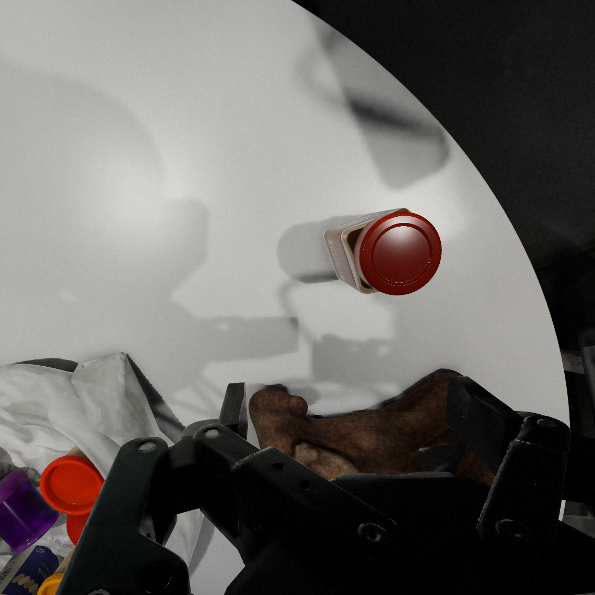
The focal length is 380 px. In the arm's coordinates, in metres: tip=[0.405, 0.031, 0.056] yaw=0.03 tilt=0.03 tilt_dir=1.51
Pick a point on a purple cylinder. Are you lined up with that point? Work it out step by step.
Purple cylinder: at (3, 507)
Where the gripper would land: (305, 315)
Error right in the image: about -0.263 m
Error up in the image: about -0.147 m
Image right, in the arm's axes = (cos(yaw), sin(yaw)) = (cos(0.03), sin(0.03)) = (1.000, 0.030)
Image up, in the arm's axes = (-sin(yaw), cos(yaw)) = (-0.030, 1.000)
Move = error right * image right + error up * image up = -0.263 * (1.000, 0.030) + (-0.147) * (-0.030, 1.000) = (-0.259, -0.155) m
New position = tip + move = (0.405, 0.031) + (-0.259, -0.155) = (0.146, -0.124) m
Distance to move = sqrt((-0.259)^2 + (-0.155)^2) = 0.302 m
Lined up (within 0.02 m)? 0.302 >= 0.02, so no
